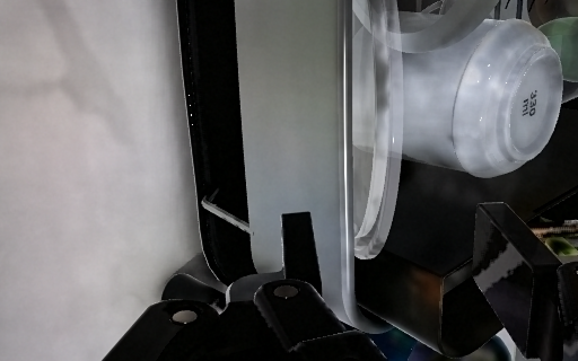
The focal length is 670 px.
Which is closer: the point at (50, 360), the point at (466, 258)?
Comparing the point at (50, 360) and the point at (466, 258), the smaller distance from the camera belongs to the point at (466, 258).
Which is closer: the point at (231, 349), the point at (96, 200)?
Comparing the point at (231, 349) and the point at (96, 200), the smaller distance from the camera belongs to the point at (231, 349).
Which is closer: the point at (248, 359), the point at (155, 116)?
Comparing the point at (248, 359) and the point at (155, 116), the smaller distance from the camera belongs to the point at (248, 359).
